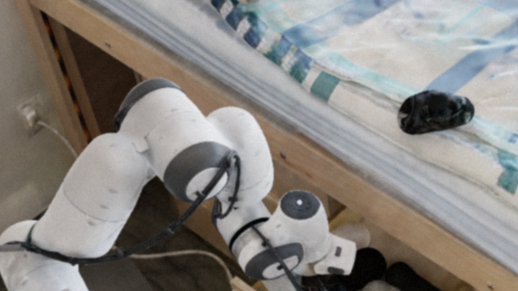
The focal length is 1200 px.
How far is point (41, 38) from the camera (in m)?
2.789
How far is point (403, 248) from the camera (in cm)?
260.9
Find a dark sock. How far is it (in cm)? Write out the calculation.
Pixel: (418, 115)
Endpoints: (397, 116), (472, 104)
Apparent size = √((472 - 397)² + (116 - 104)²) = 76 px
True size ≈ 13.5 cm
Distance = focal length × true size / apparent size = 1200 × 13.5 / 76 = 213.2 cm
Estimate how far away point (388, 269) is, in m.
2.524
